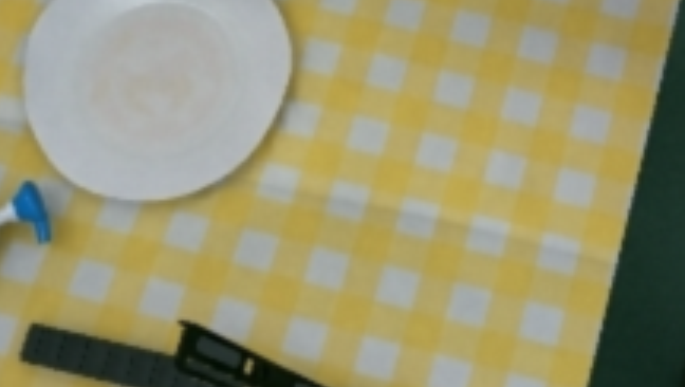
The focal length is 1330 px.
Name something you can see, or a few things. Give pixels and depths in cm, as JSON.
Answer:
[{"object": "white plate", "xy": [191, 68], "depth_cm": 104.9}, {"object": "black folding laptop stand", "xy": [201, 356], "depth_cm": 78.1}]

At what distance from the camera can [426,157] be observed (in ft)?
3.316

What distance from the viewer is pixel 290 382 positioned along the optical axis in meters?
0.885

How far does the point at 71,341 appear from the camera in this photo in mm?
998

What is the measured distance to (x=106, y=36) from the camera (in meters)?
1.065

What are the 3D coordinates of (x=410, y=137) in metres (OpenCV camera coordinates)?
(0.052, -0.043, 1.016)

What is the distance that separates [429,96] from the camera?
1024mm

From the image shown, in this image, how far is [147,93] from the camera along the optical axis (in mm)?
1048

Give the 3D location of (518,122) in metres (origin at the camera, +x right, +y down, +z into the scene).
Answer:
(0.135, -0.054, 1.010)

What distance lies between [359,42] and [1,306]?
0.333m

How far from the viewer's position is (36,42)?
105.5 centimetres

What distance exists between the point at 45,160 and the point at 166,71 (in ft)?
0.374

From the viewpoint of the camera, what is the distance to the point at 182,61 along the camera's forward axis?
105.2cm

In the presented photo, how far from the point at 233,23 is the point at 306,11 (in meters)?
0.058

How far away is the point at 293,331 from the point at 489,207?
0.171 metres
